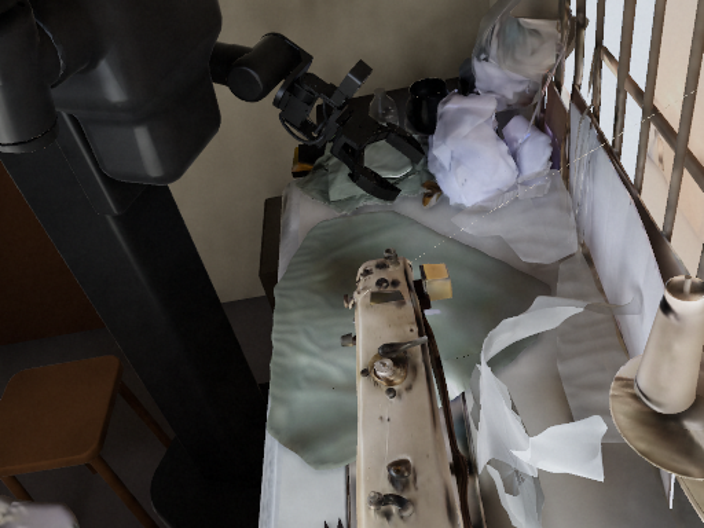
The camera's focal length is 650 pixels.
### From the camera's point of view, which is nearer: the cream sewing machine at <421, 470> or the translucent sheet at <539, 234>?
The cream sewing machine

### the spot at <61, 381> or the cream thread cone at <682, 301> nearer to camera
The cream thread cone at <682, 301>

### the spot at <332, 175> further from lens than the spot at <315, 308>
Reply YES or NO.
YES

